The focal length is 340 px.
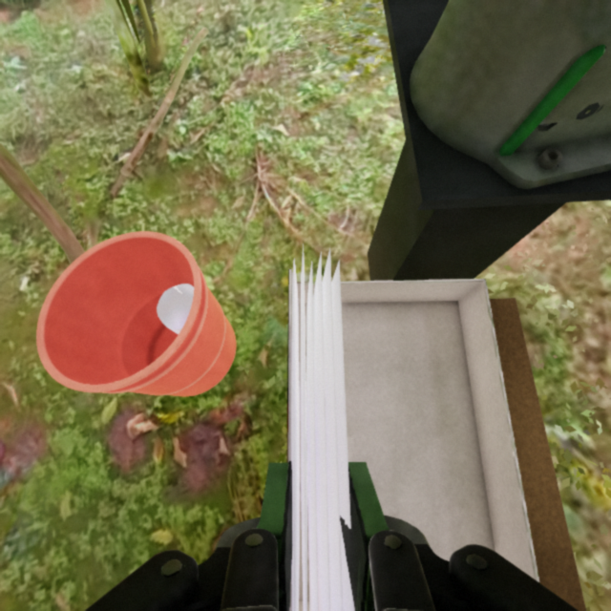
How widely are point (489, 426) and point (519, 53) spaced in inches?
10.66

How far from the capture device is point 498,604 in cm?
7.0

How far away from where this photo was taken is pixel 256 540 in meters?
0.085

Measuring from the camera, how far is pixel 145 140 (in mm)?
1029

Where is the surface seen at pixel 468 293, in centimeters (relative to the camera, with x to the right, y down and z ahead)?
(15.9, -1.2, 32.8)

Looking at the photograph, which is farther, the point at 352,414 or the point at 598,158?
the point at 352,414

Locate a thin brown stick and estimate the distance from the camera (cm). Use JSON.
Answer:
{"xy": [179, 75], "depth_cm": 111.9}

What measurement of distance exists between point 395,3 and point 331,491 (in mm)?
393

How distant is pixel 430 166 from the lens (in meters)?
0.252

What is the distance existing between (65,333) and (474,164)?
650mm

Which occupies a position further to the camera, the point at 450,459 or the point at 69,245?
the point at 69,245

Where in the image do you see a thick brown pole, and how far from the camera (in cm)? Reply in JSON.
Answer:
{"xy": [31, 191], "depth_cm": 66.8}

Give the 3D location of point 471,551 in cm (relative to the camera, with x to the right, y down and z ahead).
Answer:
(4.1, 6.0, 8.3)

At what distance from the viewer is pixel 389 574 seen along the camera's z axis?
76 mm

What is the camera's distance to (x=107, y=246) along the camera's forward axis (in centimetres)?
60.0

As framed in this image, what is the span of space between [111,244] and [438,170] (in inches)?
22.26

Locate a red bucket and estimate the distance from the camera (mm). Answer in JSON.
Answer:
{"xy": [112, 278], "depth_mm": 647}

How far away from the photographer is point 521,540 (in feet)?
0.816

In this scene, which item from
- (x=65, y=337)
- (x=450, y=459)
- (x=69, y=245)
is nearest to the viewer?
(x=450, y=459)

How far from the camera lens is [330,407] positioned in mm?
130
